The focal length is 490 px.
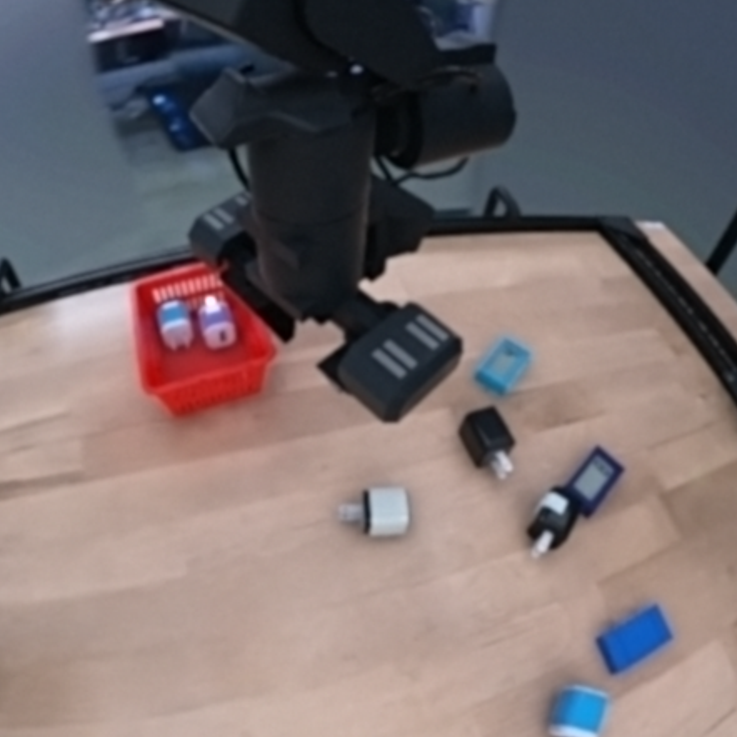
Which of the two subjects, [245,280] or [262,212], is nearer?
[262,212]

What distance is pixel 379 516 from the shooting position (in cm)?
32.3

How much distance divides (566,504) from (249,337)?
306 mm

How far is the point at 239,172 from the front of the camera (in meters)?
0.23

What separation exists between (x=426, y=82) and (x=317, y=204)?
6.8cm

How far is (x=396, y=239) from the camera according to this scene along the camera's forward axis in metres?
0.27

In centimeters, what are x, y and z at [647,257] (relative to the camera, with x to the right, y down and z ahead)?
(41.3, -17.5, 63.8)

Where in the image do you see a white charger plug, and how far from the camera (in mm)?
[382,504], 328 mm

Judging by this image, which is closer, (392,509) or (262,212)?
(262,212)

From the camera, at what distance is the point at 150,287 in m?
0.43

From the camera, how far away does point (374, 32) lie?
0.463 feet

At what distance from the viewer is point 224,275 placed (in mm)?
307

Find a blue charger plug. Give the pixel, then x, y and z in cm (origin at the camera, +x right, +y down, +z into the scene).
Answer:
[571, 707], at (13.2, 21.5, 24.1)

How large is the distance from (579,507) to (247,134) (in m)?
0.33

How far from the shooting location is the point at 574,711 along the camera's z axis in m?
0.24

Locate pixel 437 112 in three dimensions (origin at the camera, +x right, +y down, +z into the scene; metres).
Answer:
(0.030, -0.115, 0.197)

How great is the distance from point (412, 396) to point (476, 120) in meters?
0.14

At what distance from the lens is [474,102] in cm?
20.4
